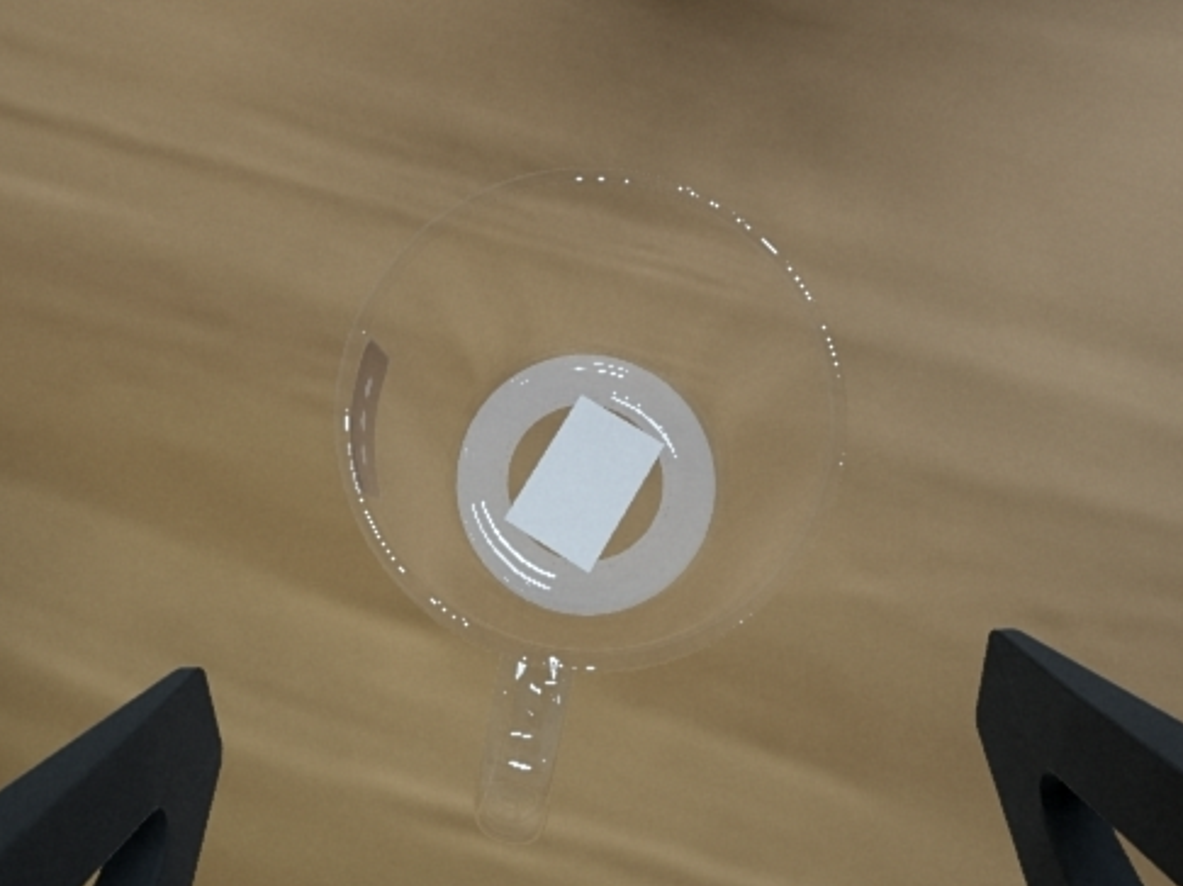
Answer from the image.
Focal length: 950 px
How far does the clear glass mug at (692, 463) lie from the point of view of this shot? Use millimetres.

around 228 mm

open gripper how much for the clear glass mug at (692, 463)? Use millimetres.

around 75 mm

